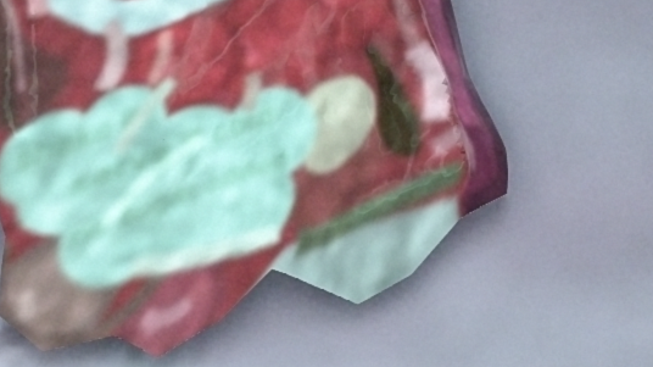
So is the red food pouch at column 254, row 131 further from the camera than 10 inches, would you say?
yes
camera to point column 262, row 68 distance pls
26.1 inches
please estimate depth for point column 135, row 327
26.5 inches
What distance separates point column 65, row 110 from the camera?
26.3 inches
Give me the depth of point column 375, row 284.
26.7 inches
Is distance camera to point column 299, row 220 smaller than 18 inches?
no
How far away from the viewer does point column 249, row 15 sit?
26.2 inches
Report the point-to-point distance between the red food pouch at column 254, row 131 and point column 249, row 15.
0.9 inches
